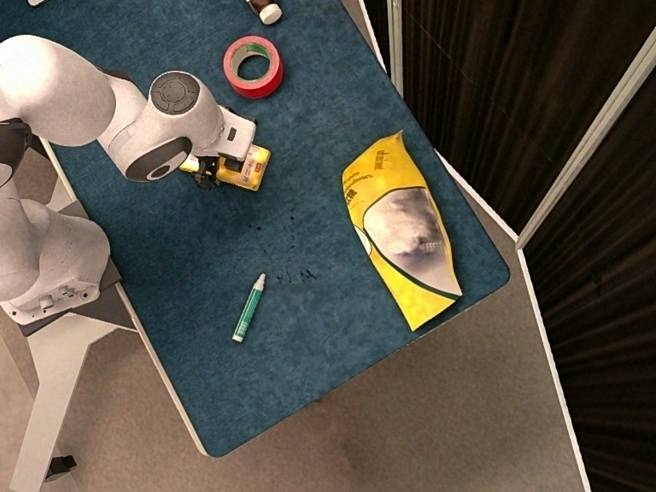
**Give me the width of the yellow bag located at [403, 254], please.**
Looks like 0.14m.

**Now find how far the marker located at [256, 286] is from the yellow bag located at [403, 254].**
The distance is about 0.27m.

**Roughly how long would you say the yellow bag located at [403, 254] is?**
0.31m, roughly.

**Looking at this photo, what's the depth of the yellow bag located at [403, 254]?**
The yellow bag located at [403, 254] sits about 1.44m away.

